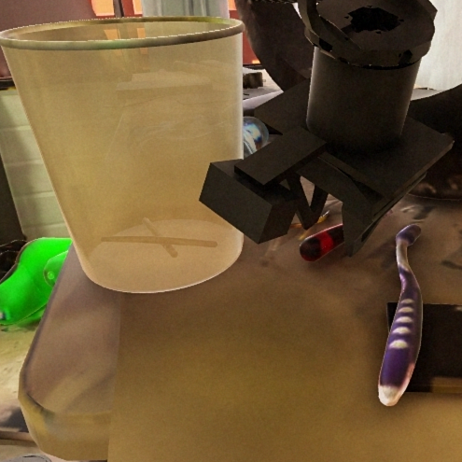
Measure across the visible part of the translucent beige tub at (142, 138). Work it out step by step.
True size ~ 12.2 cm
Edges: (40, 154), (243, 154)
Apparent size = 243 - 40 = 203 px
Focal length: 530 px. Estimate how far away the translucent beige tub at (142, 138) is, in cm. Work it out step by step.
Distance from the camera = focal length * true size / apparent size = 530 * 12.2 / 203 = 31.9 cm
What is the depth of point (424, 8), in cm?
27.9
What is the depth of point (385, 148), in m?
0.302
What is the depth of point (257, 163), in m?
0.263
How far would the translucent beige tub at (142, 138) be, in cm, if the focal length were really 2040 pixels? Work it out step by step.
Distance from the camera = focal length * true size / apparent size = 2040 * 12.2 / 203 = 122.6 cm
